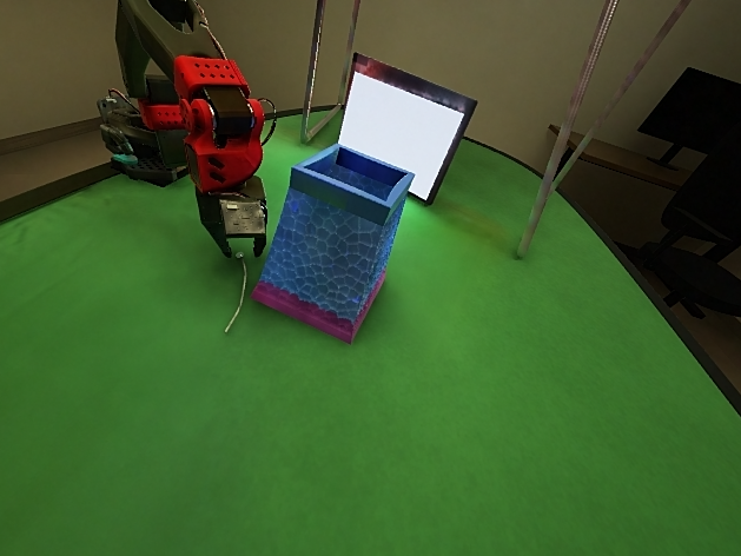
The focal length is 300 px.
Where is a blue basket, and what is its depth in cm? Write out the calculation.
Position in the image: (326, 275)
Opposite edges: (306, 323), (360, 153)
Size in pixels = sqrt((360 - 306)**2 + (323 - 153)**2) = 178 px
Actual size ~ 18.9 cm
Distance from the camera = focal length * actual size / size in pixels = 300 * 18.9 / 178 = 31.9 cm
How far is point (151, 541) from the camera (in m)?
0.183
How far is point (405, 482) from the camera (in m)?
0.241
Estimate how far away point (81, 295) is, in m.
0.287
